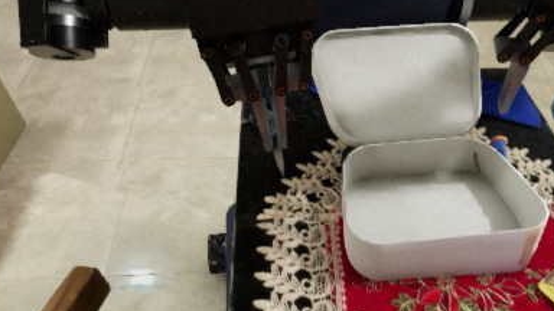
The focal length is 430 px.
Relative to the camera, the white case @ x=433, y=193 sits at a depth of 46.1 cm.
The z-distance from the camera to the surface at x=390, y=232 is 42.7 cm.
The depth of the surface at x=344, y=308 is 37.8 cm.
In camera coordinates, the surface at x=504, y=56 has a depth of 39.2 cm.
